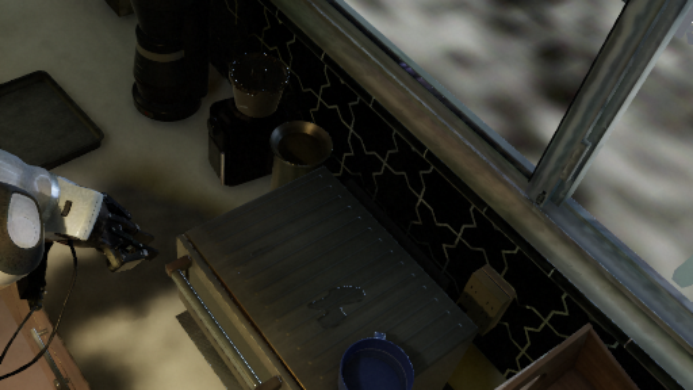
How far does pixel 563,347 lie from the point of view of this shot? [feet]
3.2
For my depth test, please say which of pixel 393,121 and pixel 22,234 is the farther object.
pixel 393,121
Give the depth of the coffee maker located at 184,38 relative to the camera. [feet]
5.0
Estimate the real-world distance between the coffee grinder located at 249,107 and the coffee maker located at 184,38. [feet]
0.8
